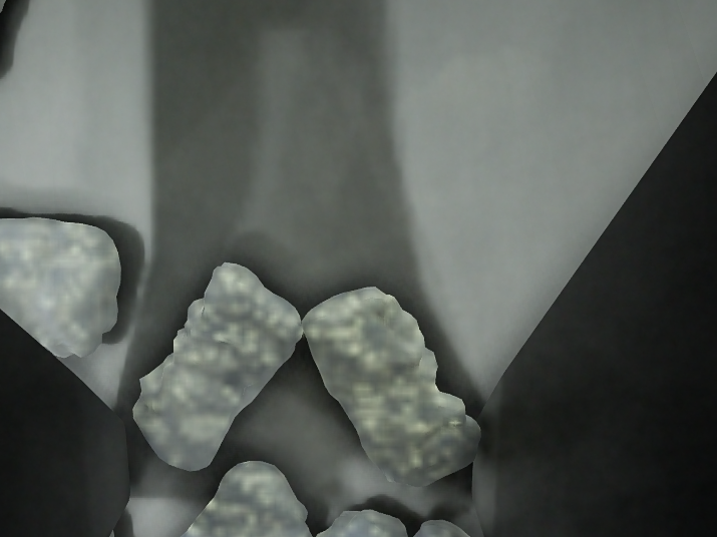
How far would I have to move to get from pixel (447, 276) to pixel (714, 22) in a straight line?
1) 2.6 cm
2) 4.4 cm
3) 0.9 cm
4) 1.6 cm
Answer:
2
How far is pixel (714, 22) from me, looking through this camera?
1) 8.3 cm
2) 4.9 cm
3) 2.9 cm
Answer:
1
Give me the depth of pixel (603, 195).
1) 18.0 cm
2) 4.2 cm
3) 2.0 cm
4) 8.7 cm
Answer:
4
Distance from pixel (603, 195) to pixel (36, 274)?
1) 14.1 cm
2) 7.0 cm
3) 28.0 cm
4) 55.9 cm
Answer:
2
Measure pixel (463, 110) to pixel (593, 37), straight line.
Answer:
1.8 cm
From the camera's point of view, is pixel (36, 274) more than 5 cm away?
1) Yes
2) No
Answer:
1
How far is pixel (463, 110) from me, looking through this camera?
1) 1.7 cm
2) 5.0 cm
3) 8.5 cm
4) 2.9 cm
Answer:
3
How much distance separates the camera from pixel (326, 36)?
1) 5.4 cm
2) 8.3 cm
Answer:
2
